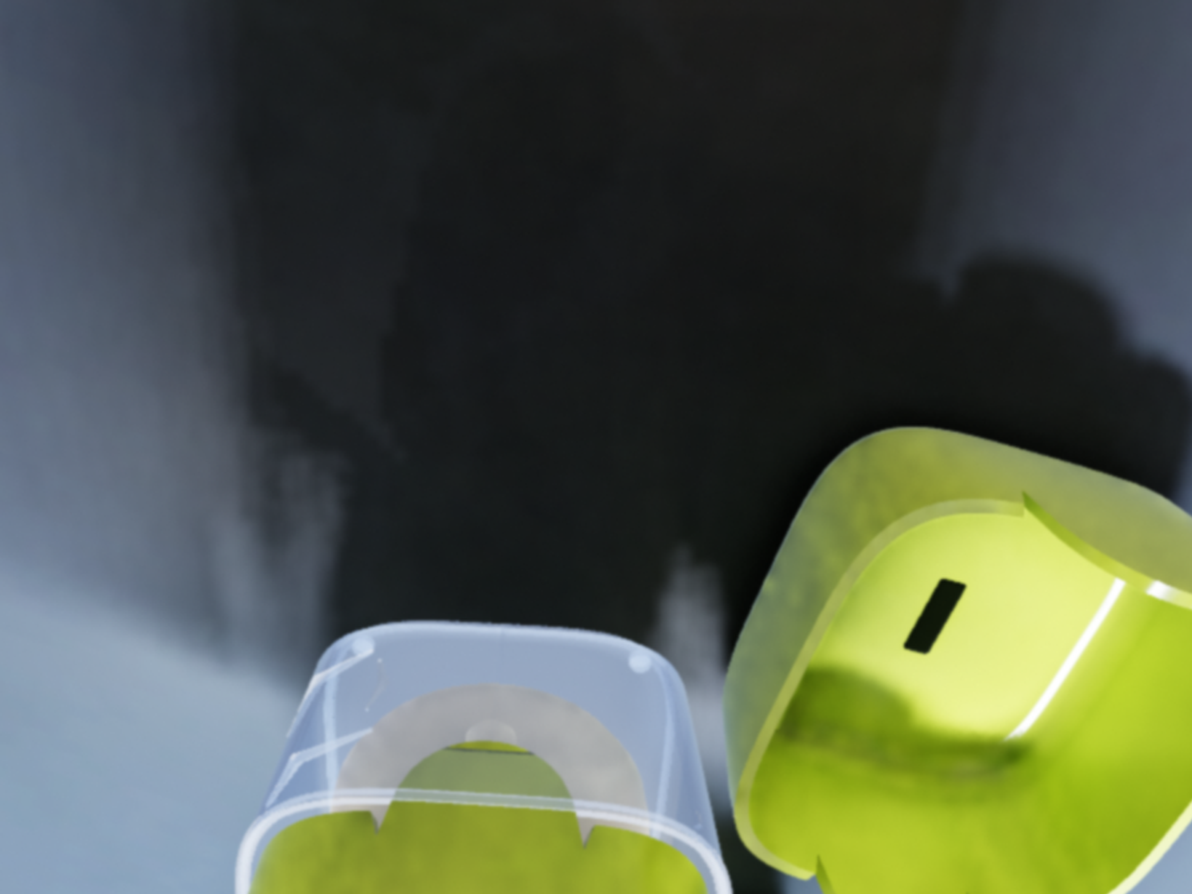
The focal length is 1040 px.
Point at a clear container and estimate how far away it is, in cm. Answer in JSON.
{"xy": [596, 699], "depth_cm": 10.4}
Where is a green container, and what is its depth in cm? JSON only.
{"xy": [1047, 717], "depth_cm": 11.7}
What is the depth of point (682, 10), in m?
0.09
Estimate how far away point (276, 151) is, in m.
0.10
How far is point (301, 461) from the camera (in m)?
0.11
